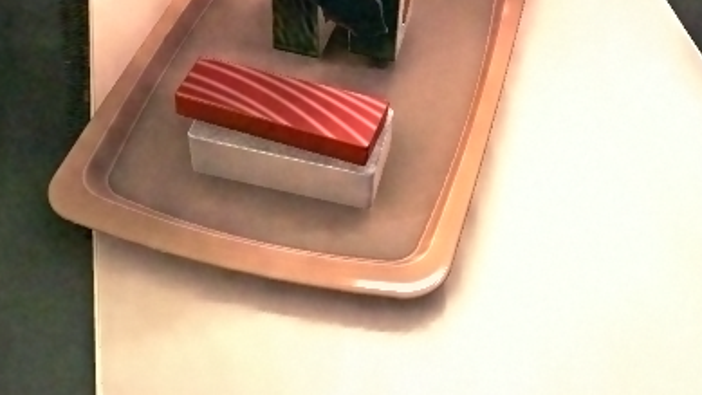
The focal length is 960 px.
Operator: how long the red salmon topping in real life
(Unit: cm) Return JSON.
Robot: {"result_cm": 7.7}
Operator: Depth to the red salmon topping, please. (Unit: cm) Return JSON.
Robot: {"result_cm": 35.2}
